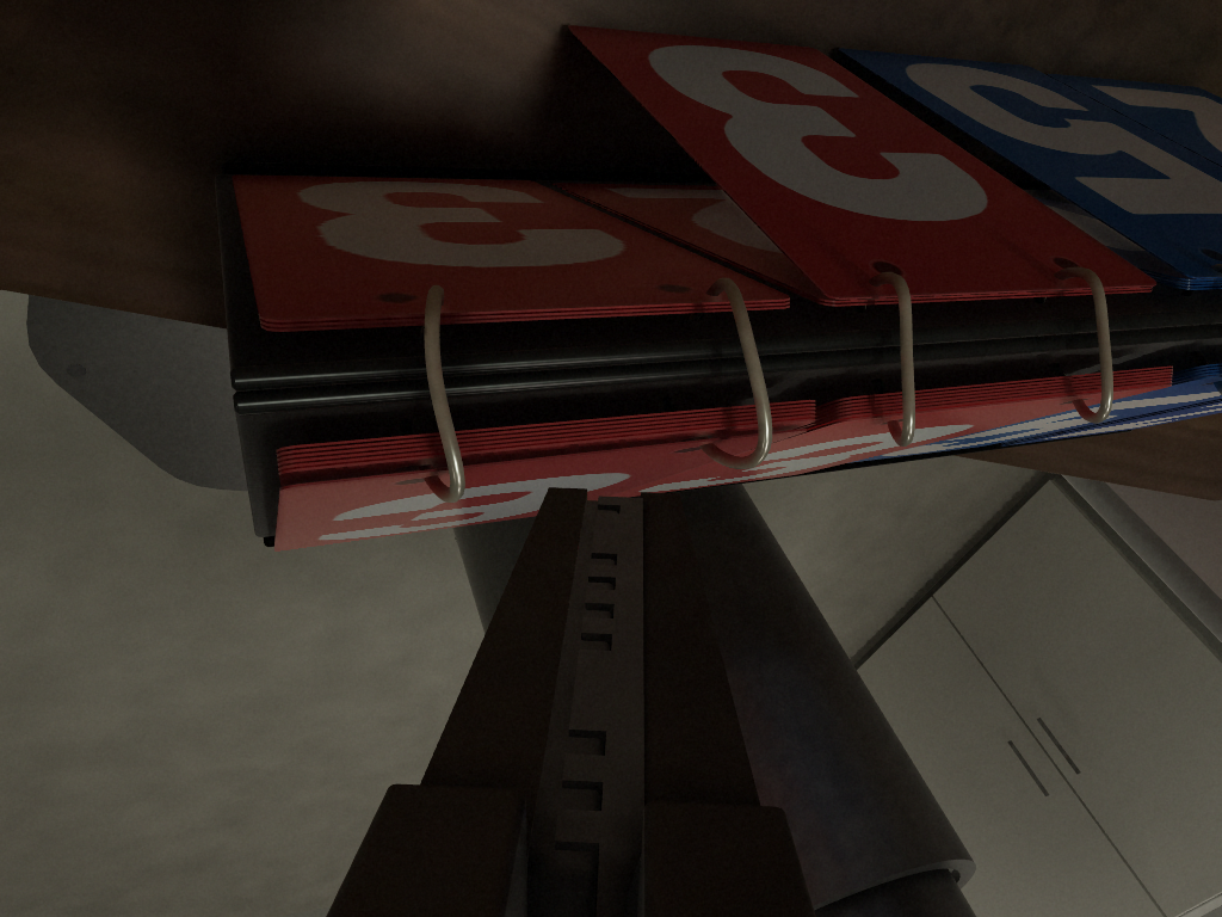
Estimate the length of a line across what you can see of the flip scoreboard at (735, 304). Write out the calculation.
Real span ≈ 12.4 cm
Endpoints: (697, 37), (760, 480)
Span in the image = √((760 - 697)² + (480 - 37)²) = 447 px
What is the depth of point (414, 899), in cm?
3.1
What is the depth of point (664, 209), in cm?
22.4
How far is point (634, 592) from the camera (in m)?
0.06
